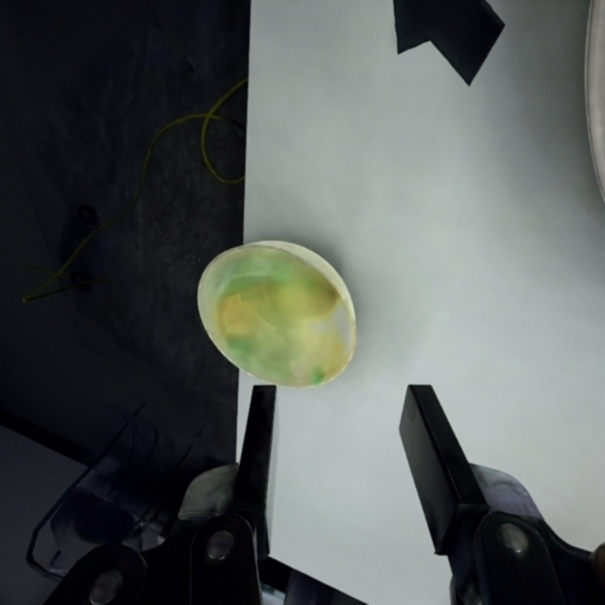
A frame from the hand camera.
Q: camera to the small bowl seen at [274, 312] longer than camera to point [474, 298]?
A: Yes.
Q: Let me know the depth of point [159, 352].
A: Point [159, 352] sits 1588 mm from the camera.
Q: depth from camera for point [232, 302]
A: Point [232, 302] is at a depth of 190 mm.
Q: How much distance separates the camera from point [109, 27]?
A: Point [109, 27] sits 902 mm from the camera.
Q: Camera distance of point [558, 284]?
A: The distance between the lens and point [558, 284] is 145 mm.
